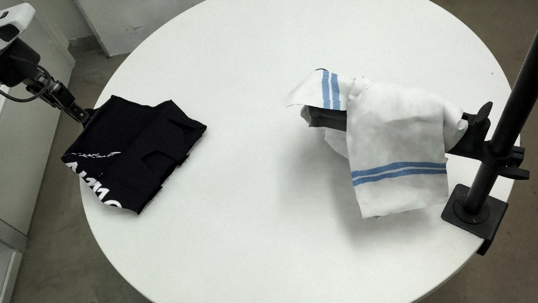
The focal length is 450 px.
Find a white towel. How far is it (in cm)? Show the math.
Pixel: (384, 138)
Endpoints: (356, 198), (382, 81)
Size in the image = √((382 - 356)² + (198 - 81)²) = 120 px
Actual size ≈ 17.4 cm
Distance from the camera = focal length × actual size / size in the image = 450 × 17.4 / 120 = 65.2 cm
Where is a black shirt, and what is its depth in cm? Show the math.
Pixel: (122, 164)
Endpoints: (93, 190), (157, 105)
Size in the image = √((157 - 93)² + (190 - 105)²) = 106 px
Actual size ≈ 20.6 cm
Distance from the camera = focal length × actual size / size in the image = 450 × 20.6 / 106 = 87.5 cm
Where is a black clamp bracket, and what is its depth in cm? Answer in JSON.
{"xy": [477, 135], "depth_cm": 56.6}
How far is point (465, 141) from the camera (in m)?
0.589
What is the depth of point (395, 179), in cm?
65.3
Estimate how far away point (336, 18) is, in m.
1.067
